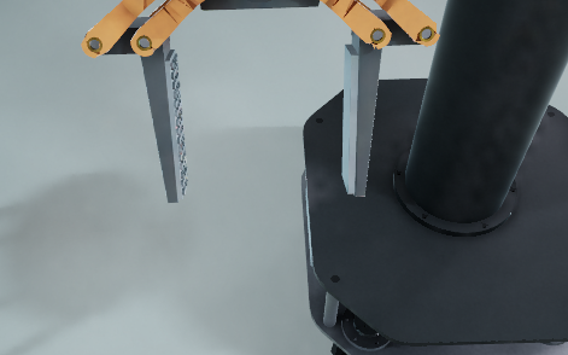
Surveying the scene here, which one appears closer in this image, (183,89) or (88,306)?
(88,306)

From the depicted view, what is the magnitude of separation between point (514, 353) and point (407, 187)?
0.997 ft

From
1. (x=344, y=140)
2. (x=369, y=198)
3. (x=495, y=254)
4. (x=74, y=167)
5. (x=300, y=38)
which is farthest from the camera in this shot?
(x=300, y=38)

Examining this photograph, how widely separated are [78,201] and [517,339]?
103.7 cm

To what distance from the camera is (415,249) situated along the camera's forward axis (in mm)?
946

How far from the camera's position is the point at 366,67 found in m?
0.26

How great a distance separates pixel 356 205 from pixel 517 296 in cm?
26.5

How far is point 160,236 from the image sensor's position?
143.7 centimetres

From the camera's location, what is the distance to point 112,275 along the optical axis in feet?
4.51

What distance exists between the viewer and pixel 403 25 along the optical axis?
0.800ft

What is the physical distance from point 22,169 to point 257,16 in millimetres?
829

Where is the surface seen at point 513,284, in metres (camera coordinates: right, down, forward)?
(0.326, 0.152, 0.911)

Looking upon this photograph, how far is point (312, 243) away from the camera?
37.47 inches

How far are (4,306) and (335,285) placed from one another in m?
0.80

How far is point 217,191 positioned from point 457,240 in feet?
2.30

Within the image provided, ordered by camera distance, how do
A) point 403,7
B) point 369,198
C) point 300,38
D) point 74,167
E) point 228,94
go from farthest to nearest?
point 300,38 → point 228,94 → point 74,167 → point 369,198 → point 403,7

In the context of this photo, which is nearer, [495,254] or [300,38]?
[495,254]

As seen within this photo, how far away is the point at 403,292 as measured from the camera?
90.2cm

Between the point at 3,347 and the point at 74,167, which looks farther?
the point at 74,167

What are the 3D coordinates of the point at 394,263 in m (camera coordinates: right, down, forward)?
(0.162, 0.126, 0.931)

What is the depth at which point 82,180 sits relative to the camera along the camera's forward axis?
1534mm

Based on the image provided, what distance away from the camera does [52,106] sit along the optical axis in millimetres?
1688

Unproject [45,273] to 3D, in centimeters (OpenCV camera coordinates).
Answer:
(-52.3, 21.0, 137.7)
